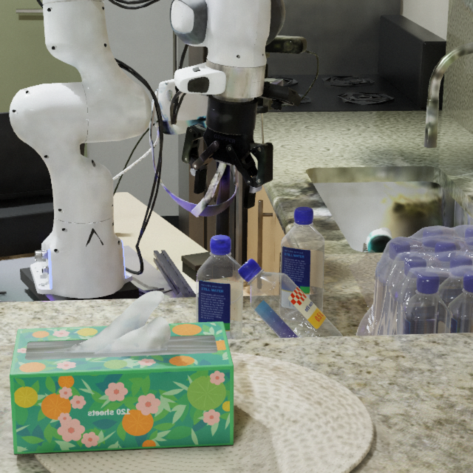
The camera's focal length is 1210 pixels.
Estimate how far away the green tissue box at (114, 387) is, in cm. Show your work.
Physical span: about 22.5 cm
Endpoints: (10, 392), (233, 383)
Apparent span = sqrt((233 - 10)^2 + (392 - 383)^2) = 223 px
Depth = focal length * physical span / apparent span = 1210 * 22.5 / 223 = 122.1 cm
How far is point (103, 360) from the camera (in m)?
1.247
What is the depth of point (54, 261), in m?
2.230
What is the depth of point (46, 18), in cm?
214.9
